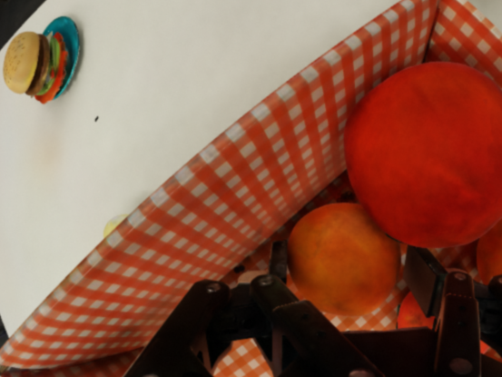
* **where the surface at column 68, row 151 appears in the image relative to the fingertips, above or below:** Above
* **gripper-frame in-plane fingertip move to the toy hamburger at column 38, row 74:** Left 28.7 centimetres and up 11.9 centimetres
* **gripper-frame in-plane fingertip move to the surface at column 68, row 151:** Left 27.0 centimetres and up 3.3 centimetres
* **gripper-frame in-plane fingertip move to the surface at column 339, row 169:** Left 0.1 centimetres and up 3.9 centimetres
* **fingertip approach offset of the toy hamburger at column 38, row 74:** 13.0 centimetres
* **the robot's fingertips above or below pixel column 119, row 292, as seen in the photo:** Above
